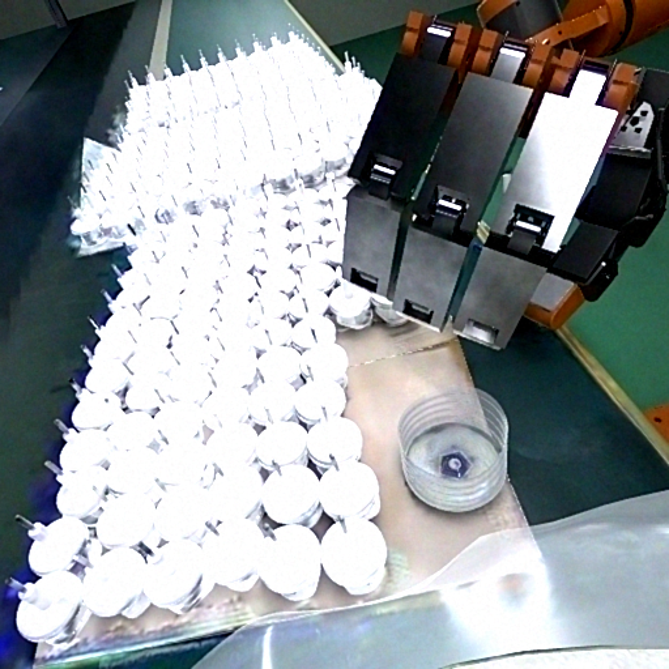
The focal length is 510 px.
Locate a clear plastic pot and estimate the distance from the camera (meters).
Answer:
(468,434), 0.329 meters

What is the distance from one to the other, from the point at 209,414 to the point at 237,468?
5.4 cm

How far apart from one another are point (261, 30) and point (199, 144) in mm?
737

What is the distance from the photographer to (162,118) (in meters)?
0.85

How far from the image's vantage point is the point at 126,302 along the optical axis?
486 millimetres

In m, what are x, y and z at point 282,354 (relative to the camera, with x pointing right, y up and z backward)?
(-0.040, -0.016, -0.392)

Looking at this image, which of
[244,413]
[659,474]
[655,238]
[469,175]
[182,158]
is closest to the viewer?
[469,175]

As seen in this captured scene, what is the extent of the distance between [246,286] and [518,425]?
262mm

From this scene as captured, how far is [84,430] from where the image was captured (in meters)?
0.38

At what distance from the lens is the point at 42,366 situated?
0.49 m

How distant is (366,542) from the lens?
275 mm

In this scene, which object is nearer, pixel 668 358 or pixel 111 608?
pixel 111 608

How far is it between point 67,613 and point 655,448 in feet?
1.17

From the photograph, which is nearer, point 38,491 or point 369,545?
point 369,545

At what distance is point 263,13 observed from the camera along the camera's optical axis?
55.78 inches

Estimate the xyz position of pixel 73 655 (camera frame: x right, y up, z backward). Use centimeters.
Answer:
(-14.9, -18.4, -29.1)

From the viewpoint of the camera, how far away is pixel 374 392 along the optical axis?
381 mm

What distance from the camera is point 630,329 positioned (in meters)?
1.30
